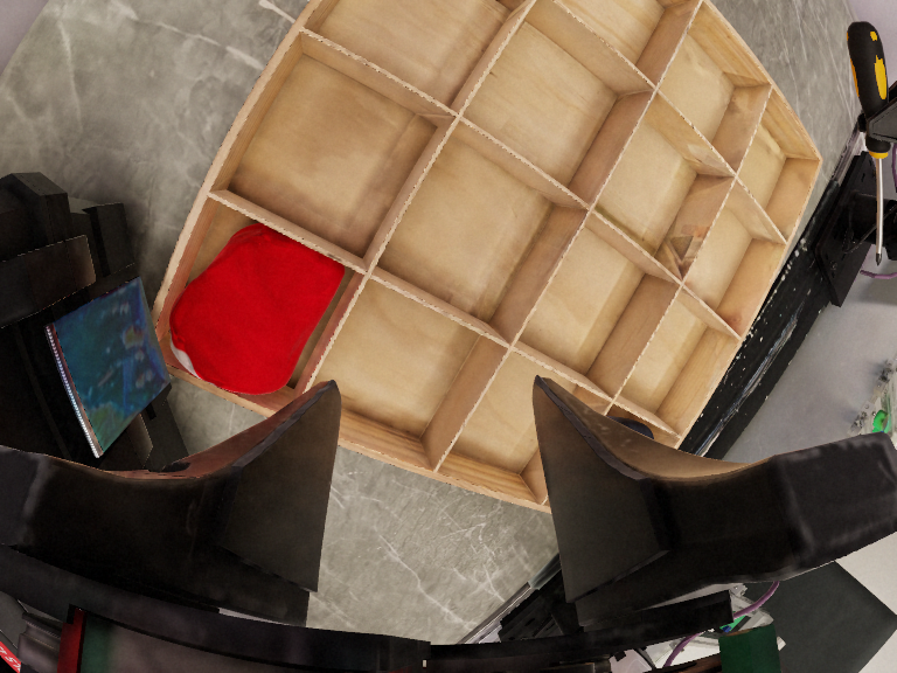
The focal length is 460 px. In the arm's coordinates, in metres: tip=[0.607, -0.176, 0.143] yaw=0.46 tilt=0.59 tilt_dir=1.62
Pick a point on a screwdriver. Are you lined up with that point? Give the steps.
Screwdriver: pixel (864, 55)
Where the gripper would land: (380, 283)
Offset right in the image ≈ 0.315 m
Offset up in the image ≈ 0.169 m
Image right, in the arm's axes = (cos(yaw), sin(yaw)) = (cos(0.46), sin(0.46)) = (0.896, 0.444)
Image up, in the arm's axes = (-sin(yaw), cos(yaw)) = (-0.444, 0.896)
Move = offset right × image right + offset up × image up = 0.315 × (0.896, 0.444) + 0.169 × (-0.444, 0.896) = (0.207, 0.291) m
Goal = tip + move = (0.607, -0.176) + (0.207, 0.291) = (0.814, 0.115) m
Distance to move = √(0.207² + 0.291²) = 0.357 m
Lined up (within 0.02 m)? 0.357 ≥ 0.02, so no
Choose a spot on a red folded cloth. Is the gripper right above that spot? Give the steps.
Red folded cloth: pixel (254, 340)
Where the gripper would land: (380, 283)
Offset right in the image ≈ -0.082 m
Offset up in the image ≈ -0.025 m
Image right, in the arm's axes = (cos(yaw), sin(yaw)) = (cos(0.46), sin(0.46)) = (0.896, 0.444)
Image up, in the arm's axes = (-sin(yaw), cos(yaw)) = (-0.444, 0.896)
Move = offset right × image right + offset up × image up = -0.082 × (0.896, 0.444) + (-0.025) × (-0.444, 0.896) = (-0.062, -0.059) m
Goal = tip + move = (0.607, -0.176) + (-0.062, -0.059) = (0.545, -0.235) m
Distance to move = √((-0.062)² + (-0.059)²) = 0.086 m
Lined up (within 0.02 m)? 0.086 ≥ 0.02, so no
